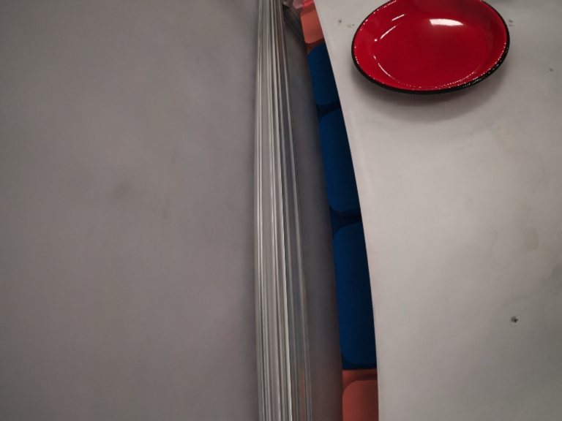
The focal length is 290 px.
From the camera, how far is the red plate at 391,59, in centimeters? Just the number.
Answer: 38.2
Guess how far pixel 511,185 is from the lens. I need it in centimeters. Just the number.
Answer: 24.2
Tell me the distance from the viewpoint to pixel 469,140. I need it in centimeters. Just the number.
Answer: 28.4
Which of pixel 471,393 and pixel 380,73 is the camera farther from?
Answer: pixel 380,73
